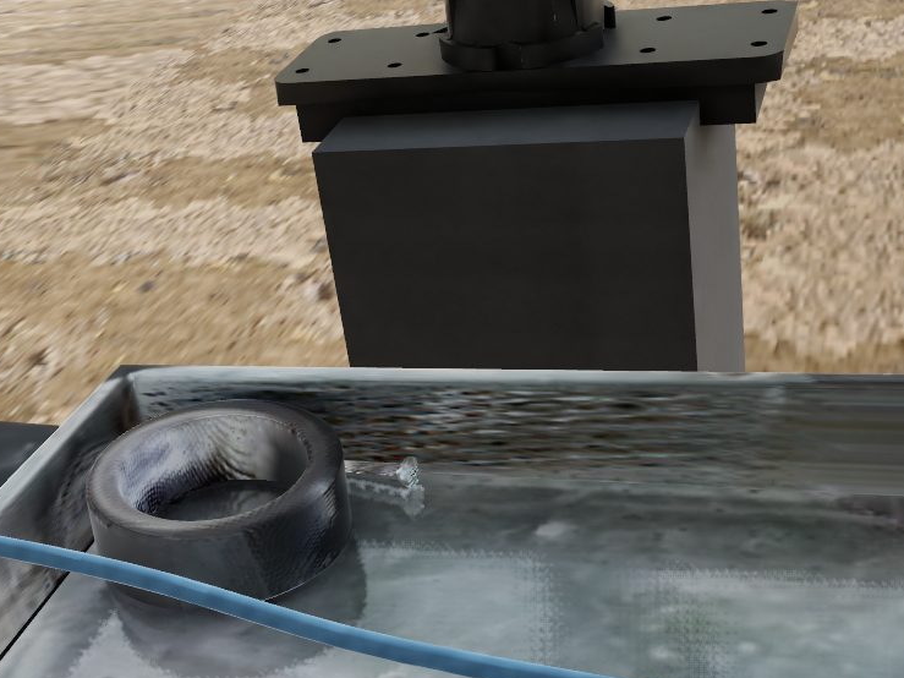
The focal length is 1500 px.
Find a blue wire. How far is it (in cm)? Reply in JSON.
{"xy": [144, 577], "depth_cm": 29.0}
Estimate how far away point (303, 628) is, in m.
0.270
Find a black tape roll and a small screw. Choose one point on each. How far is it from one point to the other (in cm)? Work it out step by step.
Black tape roll: pixel (202, 446), depth ≈ 35.9 cm
Small screw: pixel (373, 469), depth ≈ 35.1 cm
Offset in the image plane ≈ 4.1 cm
Depth offset = 35.9 − 35.1 = 0.8 cm
Straight-line distance = √(offset in the image plane² + depth offset²) = √(4.1² + 0.8²) = 4.2 cm
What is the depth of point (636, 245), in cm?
54.7
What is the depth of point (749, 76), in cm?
53.7
